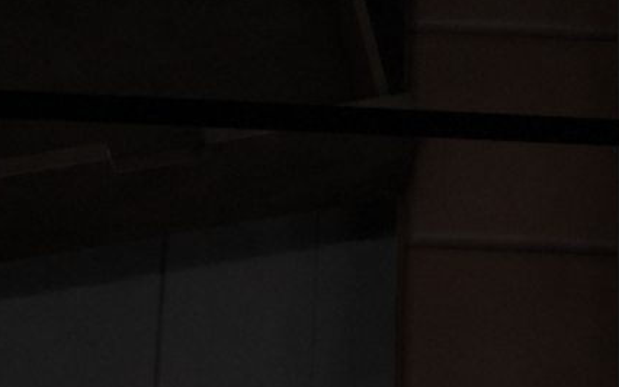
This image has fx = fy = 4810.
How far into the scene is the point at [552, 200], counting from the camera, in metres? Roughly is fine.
About 4.2 m from the camera.
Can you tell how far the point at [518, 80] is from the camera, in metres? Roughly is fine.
Close to 4.3 m.
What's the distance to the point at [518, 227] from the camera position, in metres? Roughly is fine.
4.2 m from the camera.
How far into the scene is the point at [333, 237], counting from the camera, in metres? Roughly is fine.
Around 4.5 m.
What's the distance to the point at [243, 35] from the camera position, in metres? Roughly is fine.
Estimated at 4.3 m.
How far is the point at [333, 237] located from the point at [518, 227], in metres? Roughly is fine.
The distance is about 0.3 m.
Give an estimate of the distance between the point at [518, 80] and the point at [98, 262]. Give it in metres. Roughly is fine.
Looks like 0.4 m.
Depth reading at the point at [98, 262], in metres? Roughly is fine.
About 4.4 m.
